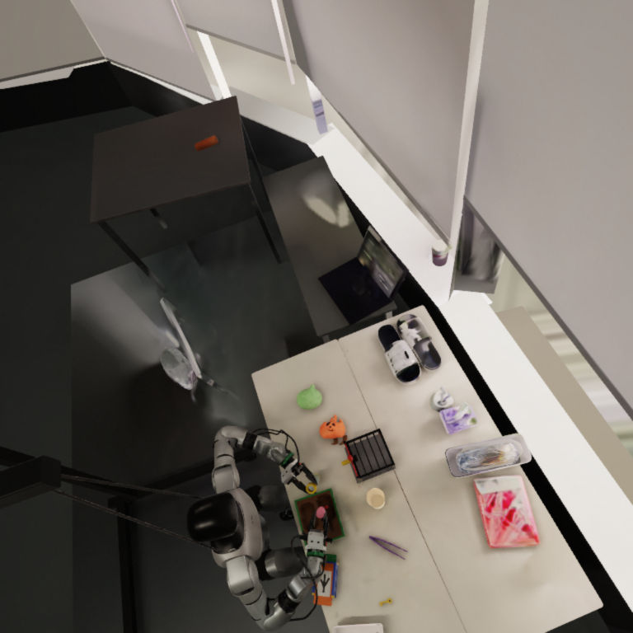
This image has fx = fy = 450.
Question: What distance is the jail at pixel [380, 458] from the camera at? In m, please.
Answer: 1.7 m

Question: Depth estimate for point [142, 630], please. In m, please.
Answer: 2.3 m

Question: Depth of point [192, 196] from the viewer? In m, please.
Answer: 2.5 m

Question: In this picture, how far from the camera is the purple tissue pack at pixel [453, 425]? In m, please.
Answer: 1.6 m

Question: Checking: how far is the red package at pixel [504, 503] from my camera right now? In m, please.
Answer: 1.5 m

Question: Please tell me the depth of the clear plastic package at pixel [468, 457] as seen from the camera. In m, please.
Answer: 1.5 m

